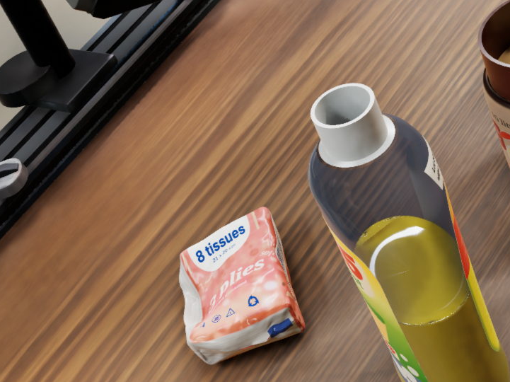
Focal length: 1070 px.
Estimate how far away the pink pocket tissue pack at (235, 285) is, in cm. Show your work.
Actual span ≈ 5.6 cm
Edges: (185, 304), (287, 267)
Span in pixels = sqrt((287 - 185)^2 + (304 - 267)^2) = 109 px
Depth = focal length * actual span / span in pixels = 1070 * 5.6 / 109 = 55.0 cm
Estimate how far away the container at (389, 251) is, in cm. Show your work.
Actual span ≈ 4.4 cm
Edges: (354, 280), (459, 231)
Span in pixels = sqrt((459 - 354)^2 + (280 - 231)^2) = 116 px
Depth = focal length * actual span / span in pixels = 1070 * 4.4 / 116 = 40.6 cm
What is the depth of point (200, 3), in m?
0.768
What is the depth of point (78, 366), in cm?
55.8
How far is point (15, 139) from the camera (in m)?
0.709
